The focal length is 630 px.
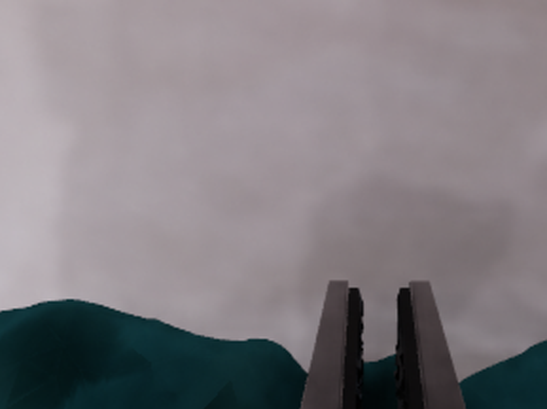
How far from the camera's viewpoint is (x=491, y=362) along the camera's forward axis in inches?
11.58

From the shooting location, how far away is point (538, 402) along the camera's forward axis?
0.126 metres

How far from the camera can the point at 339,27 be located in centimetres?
24.0

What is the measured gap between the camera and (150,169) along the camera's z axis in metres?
0.289

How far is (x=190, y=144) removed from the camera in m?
0.280

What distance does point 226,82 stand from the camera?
26.3cm

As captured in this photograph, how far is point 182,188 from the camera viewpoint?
0.290 metres

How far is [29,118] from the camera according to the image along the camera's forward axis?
294 mm

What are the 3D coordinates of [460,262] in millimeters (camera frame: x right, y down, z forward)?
(82, 25, 273)

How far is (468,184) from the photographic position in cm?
25.7

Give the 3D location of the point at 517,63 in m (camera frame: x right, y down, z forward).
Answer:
(0.095, -0.055, 0.231)

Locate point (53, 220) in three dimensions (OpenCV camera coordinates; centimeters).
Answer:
(-9.9, 0.5, 31.3)
